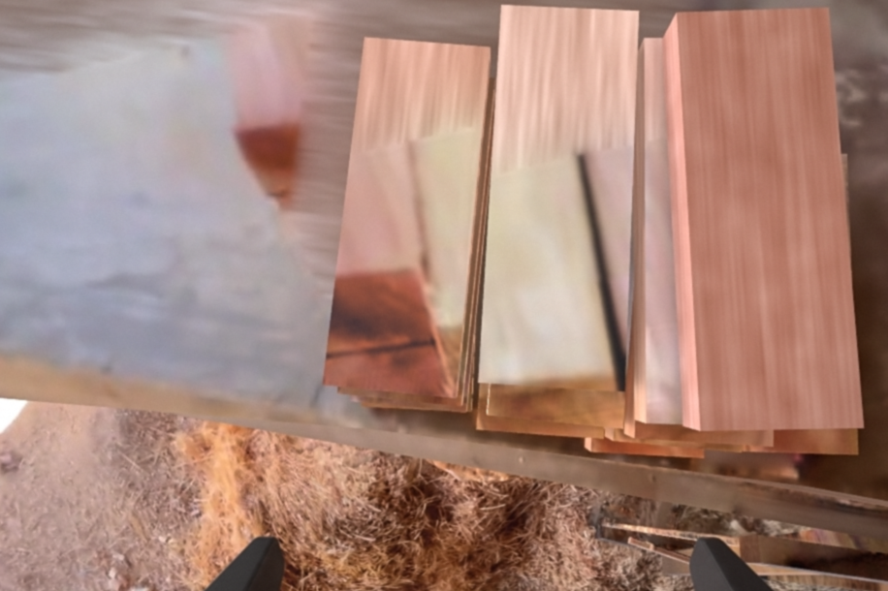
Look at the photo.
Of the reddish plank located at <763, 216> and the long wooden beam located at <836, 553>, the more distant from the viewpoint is the long wooden beam.
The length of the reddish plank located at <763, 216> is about 19.8 cm.
